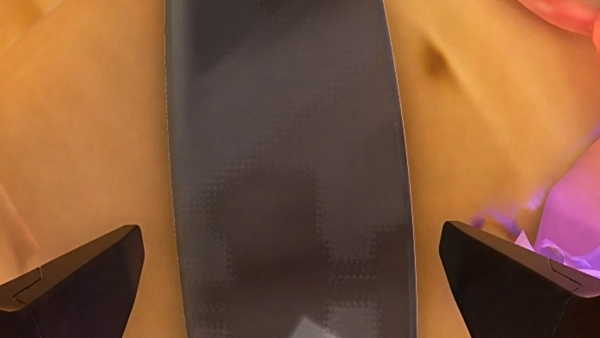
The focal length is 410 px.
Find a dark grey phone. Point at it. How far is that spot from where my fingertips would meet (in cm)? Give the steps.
Where the fingertips would meet: at (294, 241), depth ≈ 11.2 cm
Dark grey phone: at (296, 284), depth ≈ 12.5 cm
Forward = object depth - fingertip depth = 12.5 - 11.2 = 1.3 cm
Right of the fingertips ≈ 0.1 cm
Down from the fingertips ≈ 1.4 cm
Total distance = √(forward² + right² + down²) = √(1.3² + 0.1² + 1.4²) = 1.9 cm
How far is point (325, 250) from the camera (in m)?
0.124
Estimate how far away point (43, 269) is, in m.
0.075
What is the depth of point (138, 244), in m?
0.106
